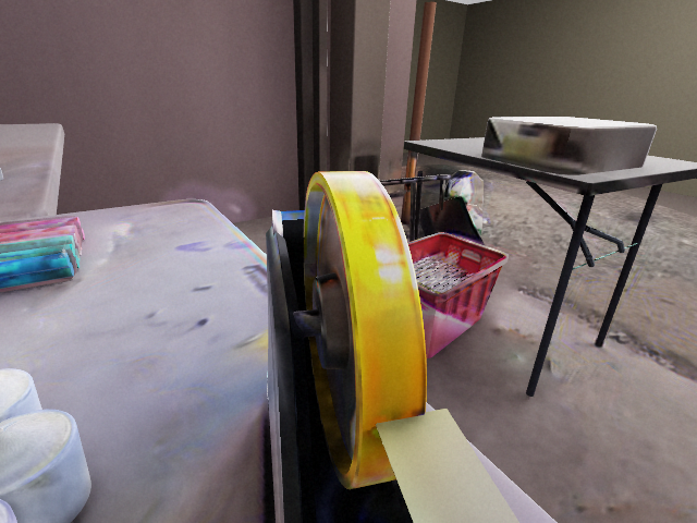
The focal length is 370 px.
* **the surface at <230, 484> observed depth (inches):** 6.5
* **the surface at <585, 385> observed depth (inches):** 52.1
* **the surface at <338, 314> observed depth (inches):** 4.0
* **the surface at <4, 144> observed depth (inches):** 37.5
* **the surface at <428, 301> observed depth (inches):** 49.4
